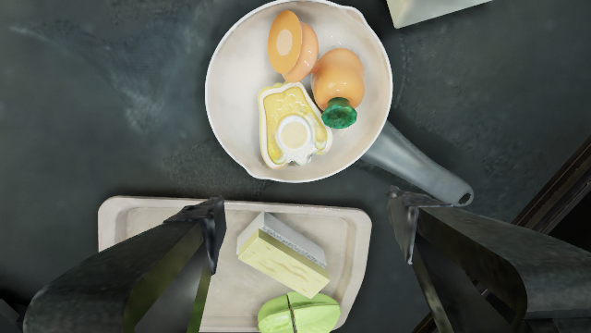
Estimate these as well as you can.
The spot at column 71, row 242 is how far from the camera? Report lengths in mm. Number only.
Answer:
291
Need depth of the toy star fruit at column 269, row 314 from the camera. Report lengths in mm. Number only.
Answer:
310
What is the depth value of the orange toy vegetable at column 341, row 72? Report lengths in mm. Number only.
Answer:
218
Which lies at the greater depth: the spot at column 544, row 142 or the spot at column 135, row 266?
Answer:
spot at column 544, row 142
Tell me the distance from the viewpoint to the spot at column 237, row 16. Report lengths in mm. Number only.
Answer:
222
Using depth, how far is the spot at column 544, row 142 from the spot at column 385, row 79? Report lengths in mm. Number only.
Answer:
162
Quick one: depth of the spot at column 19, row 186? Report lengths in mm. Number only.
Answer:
263
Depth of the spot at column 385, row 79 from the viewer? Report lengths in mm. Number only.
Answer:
225
